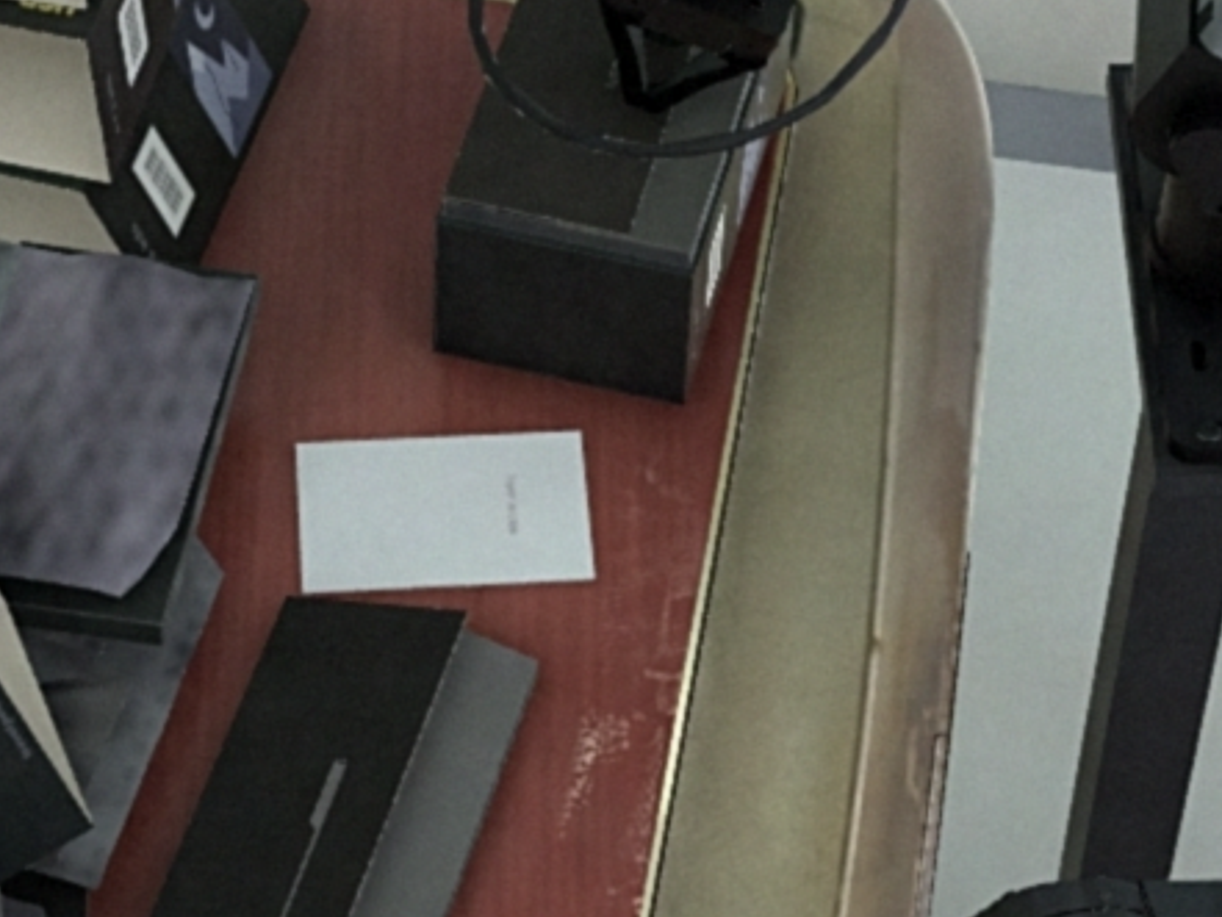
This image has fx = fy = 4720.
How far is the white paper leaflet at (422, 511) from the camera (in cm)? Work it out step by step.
Physical span ≈ 10.8 cm
Opposite edges: (299, 518), (586, 504)
Span in the image = √((586 − 299)² + (518 − 504)²) = 287 px
Distance from the camera = focal length × physical span ÷ span in the image = 4720 × 10.8 ÷ 287 = 177.6 cm
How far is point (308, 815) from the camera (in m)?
1.647
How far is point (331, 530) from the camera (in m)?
1.761
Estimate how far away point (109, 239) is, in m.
1.852
